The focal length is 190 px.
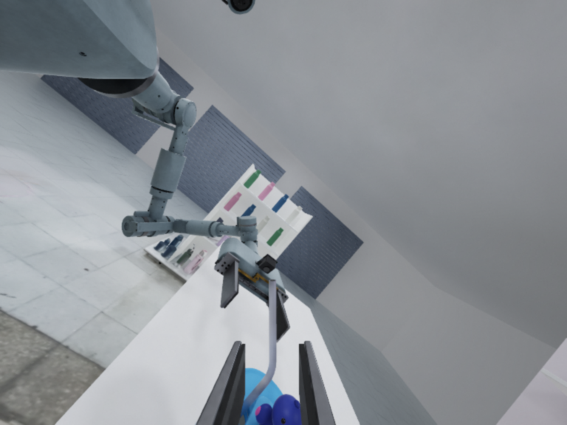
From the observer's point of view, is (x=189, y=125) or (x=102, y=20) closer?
(x=102, y=20)

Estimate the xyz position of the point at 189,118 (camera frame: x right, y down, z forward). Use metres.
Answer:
(-0.292, -0.292, 0.585)

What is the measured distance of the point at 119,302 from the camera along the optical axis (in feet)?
4.58

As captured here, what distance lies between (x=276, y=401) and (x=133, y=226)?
61.4cm

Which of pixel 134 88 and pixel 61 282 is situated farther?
pixel 61 282

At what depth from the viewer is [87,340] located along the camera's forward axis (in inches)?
42.63

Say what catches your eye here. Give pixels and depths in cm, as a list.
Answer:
- silver metal straw [252,397]: 14.7 cm

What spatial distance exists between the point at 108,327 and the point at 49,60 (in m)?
1.55

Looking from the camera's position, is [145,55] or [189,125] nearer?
[145,55]

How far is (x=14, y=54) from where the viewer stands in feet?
0.86

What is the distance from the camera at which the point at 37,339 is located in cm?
94.7

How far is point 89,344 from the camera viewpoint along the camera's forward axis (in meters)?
1.07

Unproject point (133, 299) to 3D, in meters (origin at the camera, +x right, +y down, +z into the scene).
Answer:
(-1.193, 0.689, 1.496)

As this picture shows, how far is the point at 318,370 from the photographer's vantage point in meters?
0.09

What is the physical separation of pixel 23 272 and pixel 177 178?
1405mm

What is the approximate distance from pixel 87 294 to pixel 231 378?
72.53 inches

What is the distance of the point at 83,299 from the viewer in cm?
123.9

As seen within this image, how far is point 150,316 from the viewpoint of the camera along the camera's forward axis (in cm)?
148.4
